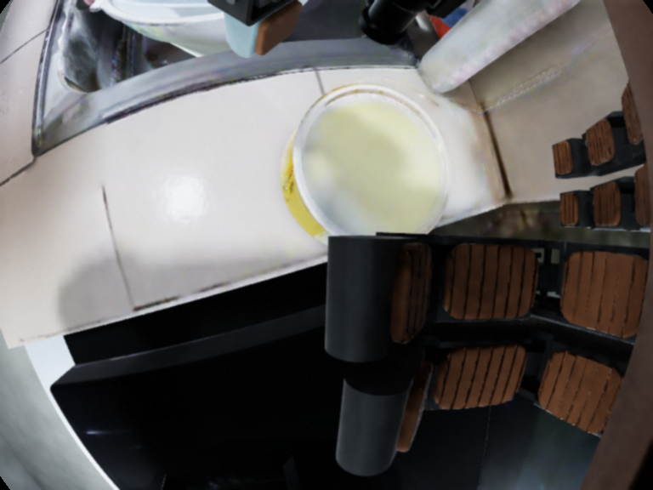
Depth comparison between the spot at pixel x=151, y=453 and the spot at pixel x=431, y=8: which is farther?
The spot at pixel x=151, y=453.

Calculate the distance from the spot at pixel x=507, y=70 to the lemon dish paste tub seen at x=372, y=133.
7.2 in.

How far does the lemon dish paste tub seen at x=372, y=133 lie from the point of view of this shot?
6.7 in.

